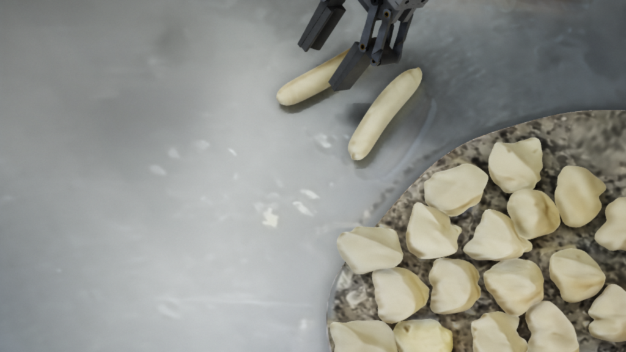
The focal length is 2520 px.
Input: Check whether the distance from the camera to point (x=189, y=150) is below 1 meter. Reply YES or NO.
Output: NO
Input: Depth to point (x=598, y=85), please. I need it in m. Round it. Just the number.
Output: 2.5
Input: How much distance separates the camera from point (x=36, y=335) (m)? Round it. Just the number.
Output: 2.4
